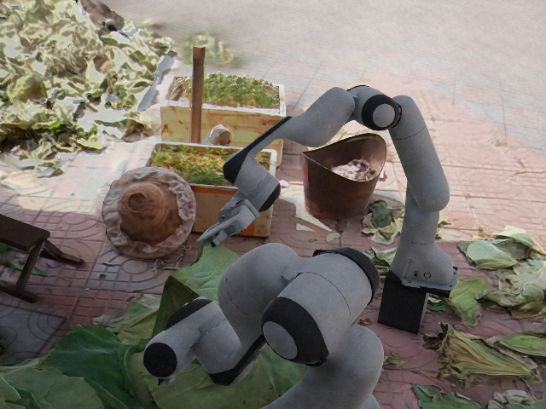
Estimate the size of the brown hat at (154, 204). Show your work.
Actual size ≈ 36.5 cm
Edge pixels: (133, 258), (169, 169)
Size in pixels = sqrt((169 - 133)^2 + (258 - 169)^2) = 96 px
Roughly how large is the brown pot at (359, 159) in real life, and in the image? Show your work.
Actual size ≈ 33.1 cm
Edge pixels: (302, 180), (380, 173)
Size in pixels = sqrt((380 - 302)^2 + (180 - 173)^2) = 78 px
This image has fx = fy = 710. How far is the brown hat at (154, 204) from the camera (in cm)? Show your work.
Depth = focal length * actual size / size in pixels = 710 * 36.5 / 96 = 269.9 cm
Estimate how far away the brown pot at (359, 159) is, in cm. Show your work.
Depth = focal length * actual size / size in pixels = 710 * 33.1 / 78 = 301.3 cm
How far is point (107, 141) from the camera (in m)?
3.53
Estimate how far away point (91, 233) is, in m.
2.82
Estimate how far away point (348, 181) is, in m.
2.92
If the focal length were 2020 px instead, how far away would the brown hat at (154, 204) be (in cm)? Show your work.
Depth = focal length * actual size / size in pixels = 2020 * 36.5 / 96 = 768.0 cm
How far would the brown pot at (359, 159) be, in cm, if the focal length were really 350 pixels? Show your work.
Depth = focal length * actual size / size in pixels = 350 * 33.1 / 78 = 148.5 cm
